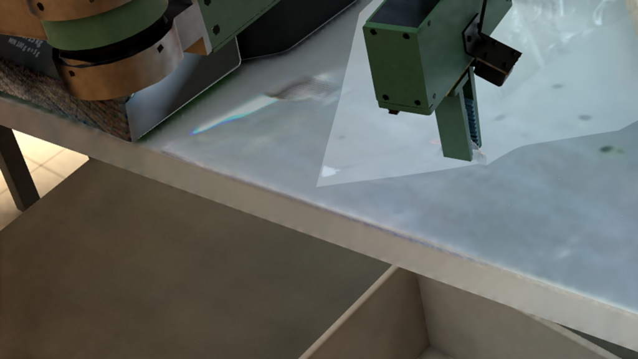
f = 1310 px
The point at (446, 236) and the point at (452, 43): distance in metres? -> 0.166
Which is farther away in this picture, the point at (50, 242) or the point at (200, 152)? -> point at (50, 242)
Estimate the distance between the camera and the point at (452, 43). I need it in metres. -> 0.942
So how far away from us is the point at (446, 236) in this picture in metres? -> 1.027
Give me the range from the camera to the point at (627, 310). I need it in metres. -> 0.930
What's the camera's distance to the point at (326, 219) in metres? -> 1.093
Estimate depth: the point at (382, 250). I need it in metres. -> 1.070
